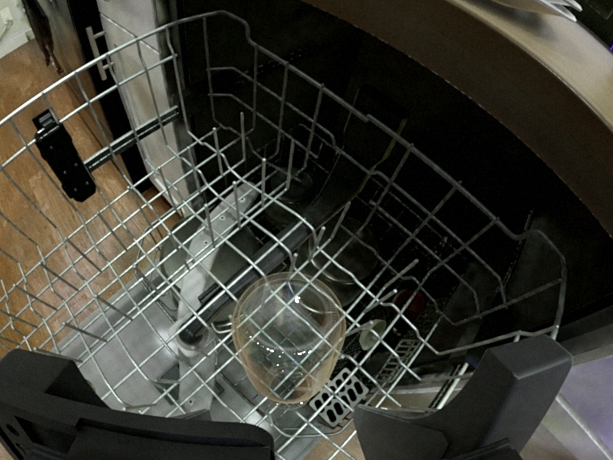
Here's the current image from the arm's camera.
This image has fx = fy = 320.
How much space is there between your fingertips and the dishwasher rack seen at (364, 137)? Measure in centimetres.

29.0 centimetres.

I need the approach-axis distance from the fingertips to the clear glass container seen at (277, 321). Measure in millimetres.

62 millimetres.

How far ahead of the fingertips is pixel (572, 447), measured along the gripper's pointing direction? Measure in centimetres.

0.8 centimetres.

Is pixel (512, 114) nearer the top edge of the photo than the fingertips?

Yes.

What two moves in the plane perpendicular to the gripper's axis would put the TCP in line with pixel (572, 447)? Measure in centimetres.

Right 37.7 centimetres, down 21.2 centimetres.

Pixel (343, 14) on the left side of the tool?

No.

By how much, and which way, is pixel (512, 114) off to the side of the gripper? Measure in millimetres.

Right 115 millimetres.

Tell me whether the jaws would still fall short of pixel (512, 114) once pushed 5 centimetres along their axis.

No.

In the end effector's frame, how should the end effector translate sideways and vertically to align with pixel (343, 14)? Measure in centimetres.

Right 3.9 centimetres, up 20.8 centimetres.

